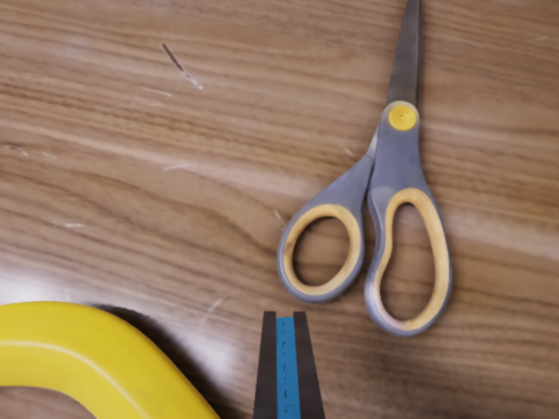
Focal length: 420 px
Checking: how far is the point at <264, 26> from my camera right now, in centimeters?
24.8
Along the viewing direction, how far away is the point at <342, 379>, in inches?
7.8
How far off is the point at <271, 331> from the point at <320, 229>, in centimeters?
10.6
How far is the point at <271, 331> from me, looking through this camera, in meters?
0.115
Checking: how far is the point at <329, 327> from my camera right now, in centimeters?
20.3
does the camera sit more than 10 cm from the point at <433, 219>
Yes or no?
yes
